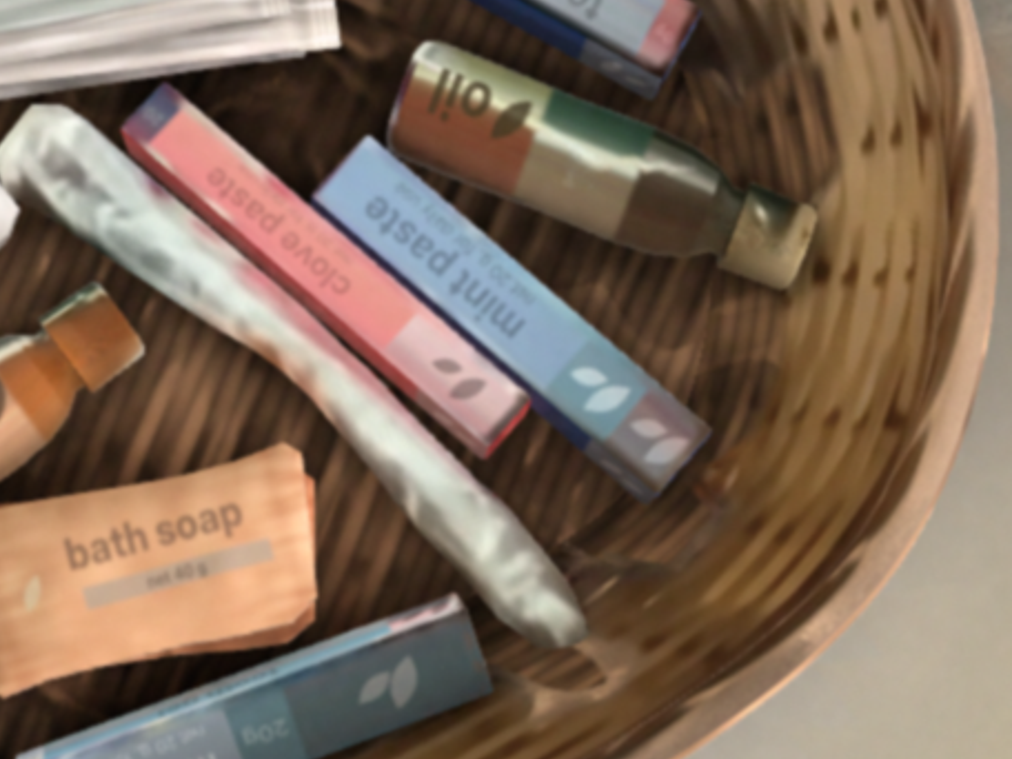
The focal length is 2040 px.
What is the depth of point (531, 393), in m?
0.488
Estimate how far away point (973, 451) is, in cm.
51.8
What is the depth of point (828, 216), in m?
0.496
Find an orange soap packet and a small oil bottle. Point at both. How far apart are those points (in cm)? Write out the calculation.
Orange soap packet: pixel (245, 535), depth ~ 46.6 cm
Small oil bottle: pixel (600, 147), depth ~ 49.0 cm
Gap in the image plane ~ 12.5 cm
Depth gap = 49.0 - 46.6 = 2.4 cm
Straight-line distance = sqrt(gap in the image plane**2 + depth gap**2) = sqrt(12.5**2 + 2.4**2) = 12.7 cm
